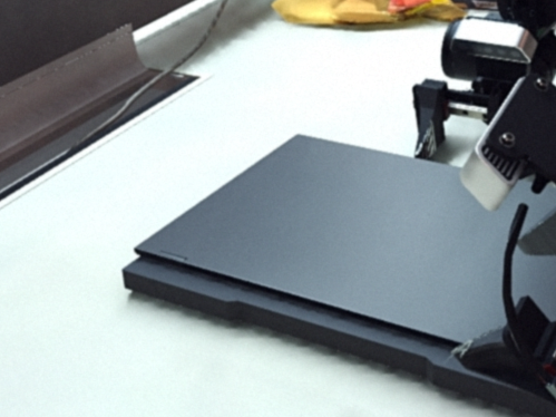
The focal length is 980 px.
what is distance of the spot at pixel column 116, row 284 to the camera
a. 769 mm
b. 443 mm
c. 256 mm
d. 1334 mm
a
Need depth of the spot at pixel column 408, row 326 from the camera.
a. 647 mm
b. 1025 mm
a
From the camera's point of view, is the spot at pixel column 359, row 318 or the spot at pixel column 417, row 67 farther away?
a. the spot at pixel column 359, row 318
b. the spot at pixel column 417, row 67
b
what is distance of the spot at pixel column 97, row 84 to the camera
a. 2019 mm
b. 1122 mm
b
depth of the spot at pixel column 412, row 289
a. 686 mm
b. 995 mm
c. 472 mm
a
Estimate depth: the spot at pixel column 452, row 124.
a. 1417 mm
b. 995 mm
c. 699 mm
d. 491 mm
b
